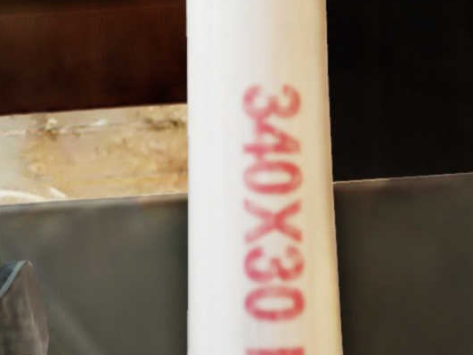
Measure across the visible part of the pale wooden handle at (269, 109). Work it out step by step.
Physical size ≈ 3.1 cm
Edges: (188, 110), (329, 109)
Size in pixels = √((329 - 188)² + (110 - 109)²) = 141 px
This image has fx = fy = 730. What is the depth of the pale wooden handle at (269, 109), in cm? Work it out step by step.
Depth = focal length · physical size / size in pixels = 730 · 3.1 / 141 = 16.0 cm
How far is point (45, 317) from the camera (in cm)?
10.3
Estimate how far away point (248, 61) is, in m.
0.155
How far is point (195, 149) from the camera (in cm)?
15.7
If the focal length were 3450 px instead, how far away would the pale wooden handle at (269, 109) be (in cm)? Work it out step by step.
Depth = focal length · physical size / size in pixels = 3450 · 3.1 / 141 = 75.9 cm
